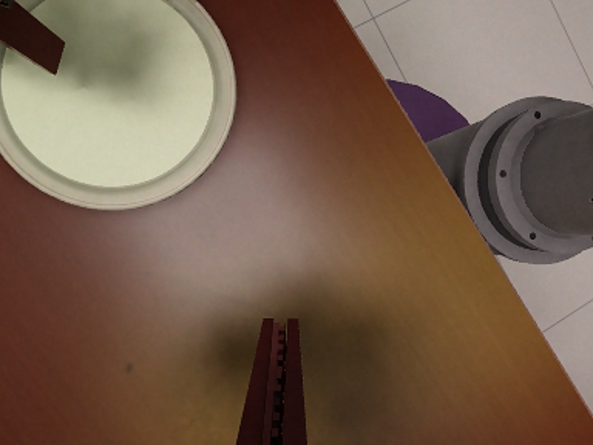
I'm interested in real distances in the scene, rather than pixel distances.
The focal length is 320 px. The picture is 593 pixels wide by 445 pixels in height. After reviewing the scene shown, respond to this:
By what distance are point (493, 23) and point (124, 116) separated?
1.28m

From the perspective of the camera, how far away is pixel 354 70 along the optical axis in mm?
255

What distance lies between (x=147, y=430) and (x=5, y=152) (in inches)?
9.00

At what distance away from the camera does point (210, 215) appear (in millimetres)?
246

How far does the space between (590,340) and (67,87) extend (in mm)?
1566

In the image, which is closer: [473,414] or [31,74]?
[31,74]

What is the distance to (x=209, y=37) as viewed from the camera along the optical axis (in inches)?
9.50

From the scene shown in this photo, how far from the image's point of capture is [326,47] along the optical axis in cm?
25.3

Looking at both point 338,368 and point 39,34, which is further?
point 338,368

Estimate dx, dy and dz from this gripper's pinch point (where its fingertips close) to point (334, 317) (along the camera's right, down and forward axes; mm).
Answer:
(36, 33, 138)

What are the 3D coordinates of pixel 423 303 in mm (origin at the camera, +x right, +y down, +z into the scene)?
(106, 68, 263)

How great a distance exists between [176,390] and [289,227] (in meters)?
0.15

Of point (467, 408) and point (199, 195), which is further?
point (467, 408)

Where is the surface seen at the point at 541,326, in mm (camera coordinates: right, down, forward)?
(844, 359, 1078)

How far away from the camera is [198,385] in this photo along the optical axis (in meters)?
0.25

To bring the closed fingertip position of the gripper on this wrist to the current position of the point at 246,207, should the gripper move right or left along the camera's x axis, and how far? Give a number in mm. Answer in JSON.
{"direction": "left", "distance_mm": 34}

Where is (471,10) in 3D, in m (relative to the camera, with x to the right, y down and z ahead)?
(0.584, -0.708, 1.045)

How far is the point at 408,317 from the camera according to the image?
261 millimetres

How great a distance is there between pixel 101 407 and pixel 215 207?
172 millimetres

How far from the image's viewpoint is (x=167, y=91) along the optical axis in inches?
9.30

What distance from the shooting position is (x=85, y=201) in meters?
0.23

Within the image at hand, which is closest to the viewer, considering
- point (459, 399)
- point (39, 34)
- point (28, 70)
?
point (39, 34)

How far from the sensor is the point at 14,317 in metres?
0.23

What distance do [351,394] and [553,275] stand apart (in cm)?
118.1

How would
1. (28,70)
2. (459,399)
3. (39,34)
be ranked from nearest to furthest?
(39,34) < (28,70) < (459,399)

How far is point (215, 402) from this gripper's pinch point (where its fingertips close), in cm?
17.2

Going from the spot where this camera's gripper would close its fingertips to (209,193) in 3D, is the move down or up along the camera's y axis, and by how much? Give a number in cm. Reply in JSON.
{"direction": "up", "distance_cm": 6.6}
